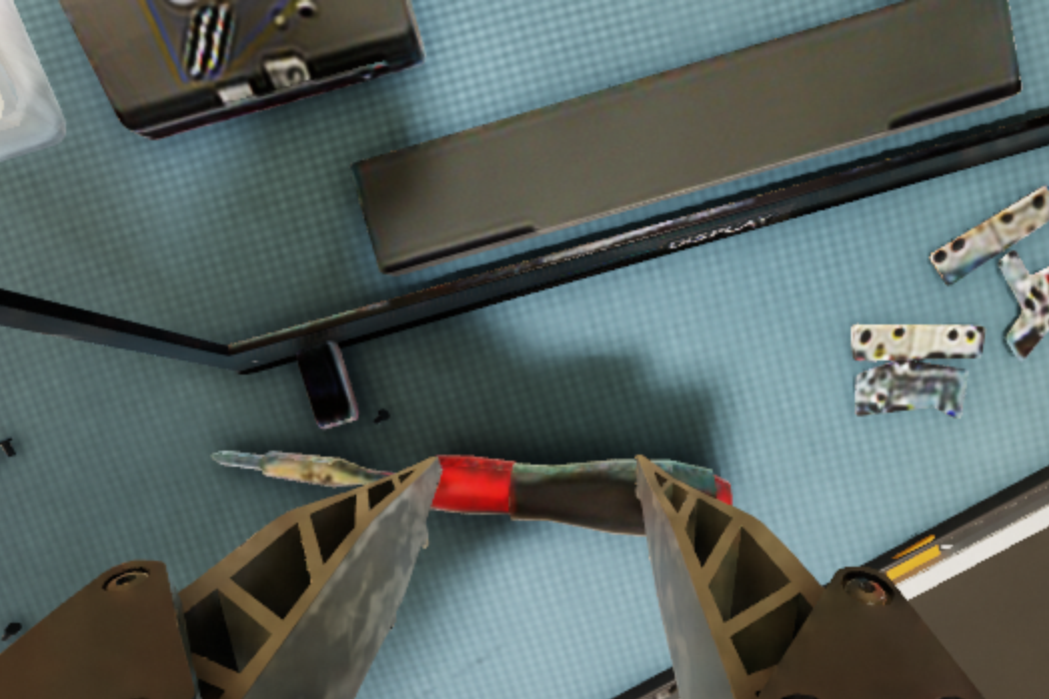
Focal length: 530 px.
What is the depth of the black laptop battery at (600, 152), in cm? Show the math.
Actual size ≈ 20.6 cm
Endpoints: (364, 220), (1012, 35)
Size in the image = √((1012 - 364)² + (220 - 35)²) = 674 px
Distance = focal length × actual size / size in the image = 530 × 20.6 / 674 = 16.2 cm
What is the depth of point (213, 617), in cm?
7.4
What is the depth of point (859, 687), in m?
0.052
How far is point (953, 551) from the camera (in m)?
0.178
